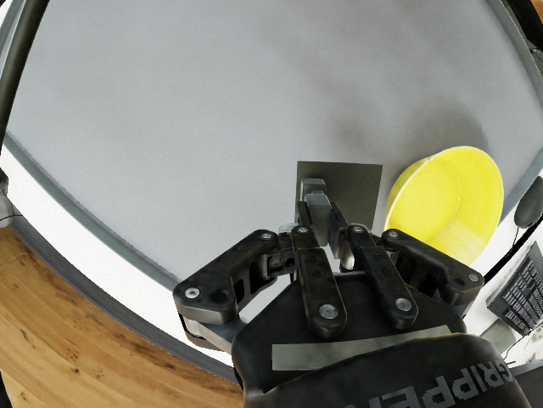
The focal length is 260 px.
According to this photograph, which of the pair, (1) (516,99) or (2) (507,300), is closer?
(1) (516,99)

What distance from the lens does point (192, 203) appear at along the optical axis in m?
0.30

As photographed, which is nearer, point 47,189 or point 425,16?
point 425,16

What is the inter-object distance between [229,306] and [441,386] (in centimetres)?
6.7

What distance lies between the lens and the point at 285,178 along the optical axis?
285mm

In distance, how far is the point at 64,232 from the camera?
1.073ft

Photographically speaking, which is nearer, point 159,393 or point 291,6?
point 291,6

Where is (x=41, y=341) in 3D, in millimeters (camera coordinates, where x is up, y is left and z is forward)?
(-835, 1404, 935)

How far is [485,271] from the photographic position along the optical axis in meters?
0.35

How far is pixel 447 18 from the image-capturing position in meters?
0.20

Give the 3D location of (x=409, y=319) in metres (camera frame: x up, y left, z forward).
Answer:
(-0.036, -0.043, 0.066)

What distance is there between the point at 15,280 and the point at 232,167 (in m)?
1.90

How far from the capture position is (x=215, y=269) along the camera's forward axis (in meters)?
0.10

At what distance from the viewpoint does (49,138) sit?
26.0cm

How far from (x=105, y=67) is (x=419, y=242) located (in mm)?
346

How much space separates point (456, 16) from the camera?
0.630 ft

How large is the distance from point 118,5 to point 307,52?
23.2 centimetres
